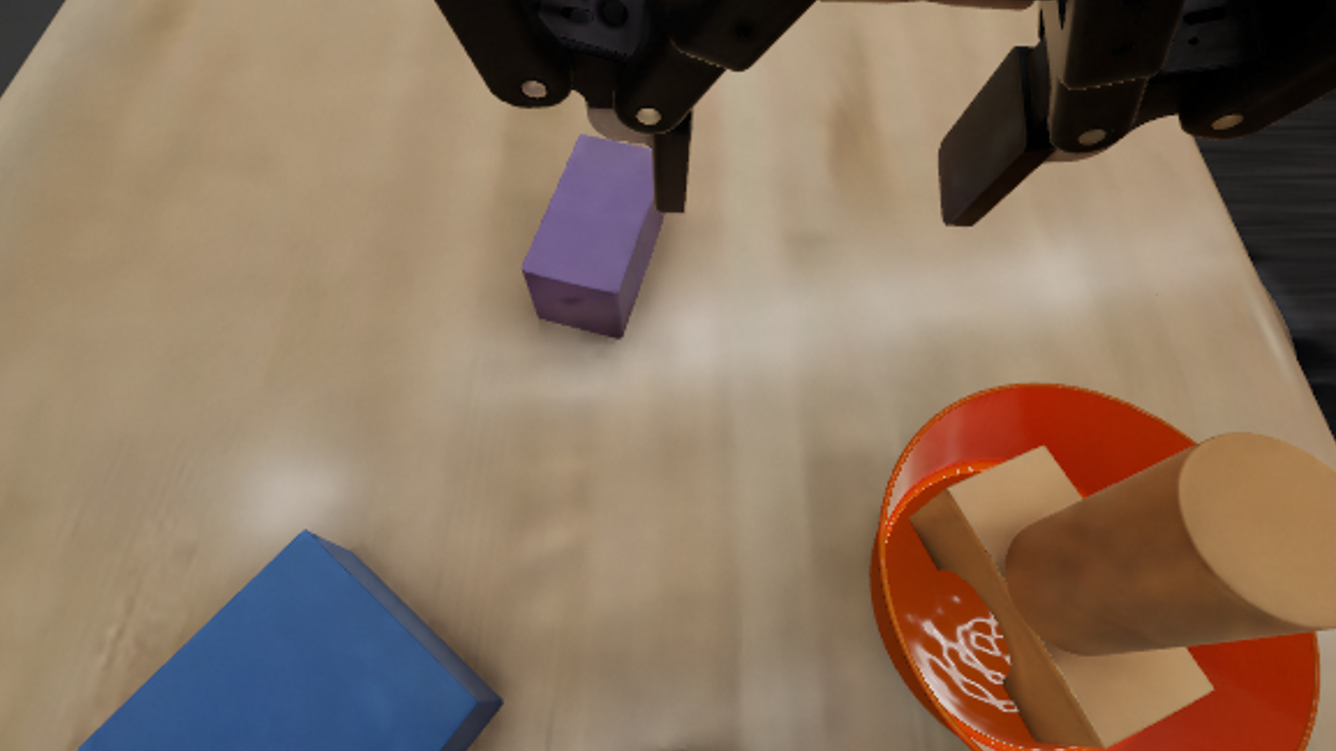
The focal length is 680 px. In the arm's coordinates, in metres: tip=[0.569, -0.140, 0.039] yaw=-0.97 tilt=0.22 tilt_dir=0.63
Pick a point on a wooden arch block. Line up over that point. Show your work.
Wooden arch block: at (1078, 689)
Where the gripper would land: (749, 390)
Error right in the image ≈ 0.083 m
Error up in the image ≈ -0.103 m
Image right, in the arm's axes = (cos(yaw), sin(yaw)) = (cos(-0.97), sin(-0.97)) = (0.565, -0.825)
Image up, in the arm's axes = (-sin(yaw), cos(yaw)) = (0.825, 0.565)
Move = error right * image right + error up * image up = 0.083 * (0.565, -0.825) + (-0.103) * (0.825, 0.565) = (-0.038, -0.127) m
New position = tip + move = (0.569, -0.140) + (-0.038, -0.127) = (0.531, -0.267) m
Distance to move = sqrt((-0.038)^2 + (-0.127)^2) = 0.133 m
Already lined up (within 0.02 m)? 0.133 >= 0.02, so no
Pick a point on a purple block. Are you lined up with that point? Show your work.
Purple block: at (579, 257)
Where the gripper would land: (749, 390)
Error right in the image ≈ -0.068 m
Error up in the image ≈ 0.034 m
Image right, in the arm's axes = (cos(yaw), sin(yaw)) = (cos(-0.97), sin(-0.97)) = (0.565, -0.825)
Image up, in the arm's axes = (-sin(yaw), cos(yaw)) = (0.825, 0.565)
Move = error right * image right + error up * image up = -0.068 * (0.565, -0.825) + 0.034 * (0.825, 0.565) = (-0.010, 0.075) m
New position = tip + move = (0.569, -0.140) + (-0.010, 0.075) = (0.559, -0.065) m
Distance to move = sqrt((-0.010)^2 + 0.075^2) = 0.076 m
Lined up (within 0.02 m)? 0.076 >= 0.02, so no
